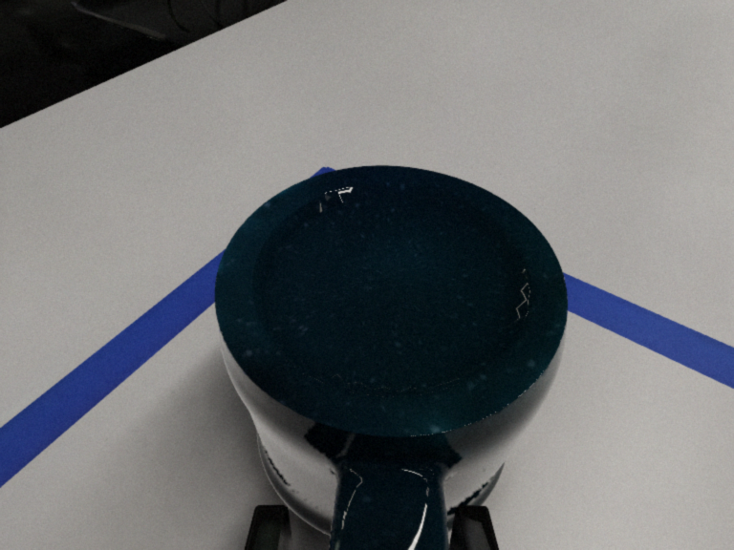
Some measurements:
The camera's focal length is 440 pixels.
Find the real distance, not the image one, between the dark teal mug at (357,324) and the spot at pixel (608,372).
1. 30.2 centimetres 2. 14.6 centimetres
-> 2. 14.6 centimetres
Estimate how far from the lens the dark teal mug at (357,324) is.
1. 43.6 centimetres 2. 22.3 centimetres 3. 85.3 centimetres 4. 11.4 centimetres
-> 4. 11.4 centimetres
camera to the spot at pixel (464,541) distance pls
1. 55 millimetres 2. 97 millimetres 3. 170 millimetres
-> 2. 97 millimetres
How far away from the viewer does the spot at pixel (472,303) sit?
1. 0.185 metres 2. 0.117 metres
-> 2. 0.117 metres
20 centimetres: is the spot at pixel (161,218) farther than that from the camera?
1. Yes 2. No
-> 1. Yes
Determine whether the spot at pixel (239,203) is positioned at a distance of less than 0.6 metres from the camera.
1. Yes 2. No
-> 1. Yes
